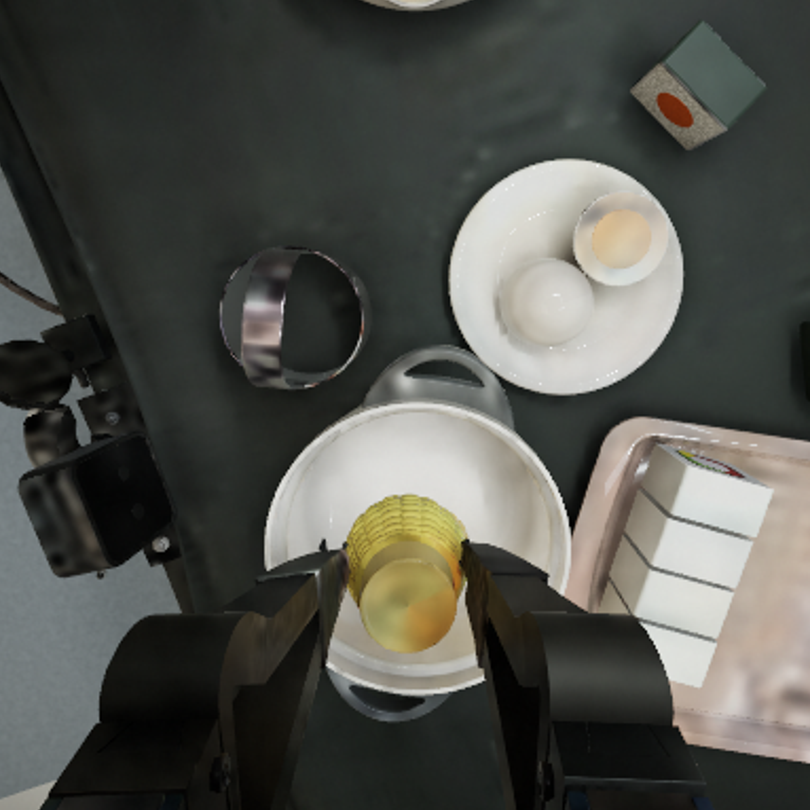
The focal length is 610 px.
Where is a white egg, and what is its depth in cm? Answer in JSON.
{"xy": [550, 301], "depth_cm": 23.9}
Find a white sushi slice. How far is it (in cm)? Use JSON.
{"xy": [718, 559], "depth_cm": 24.4}
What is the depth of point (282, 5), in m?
0.26
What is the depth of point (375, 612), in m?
0.15
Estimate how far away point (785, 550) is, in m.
0.28
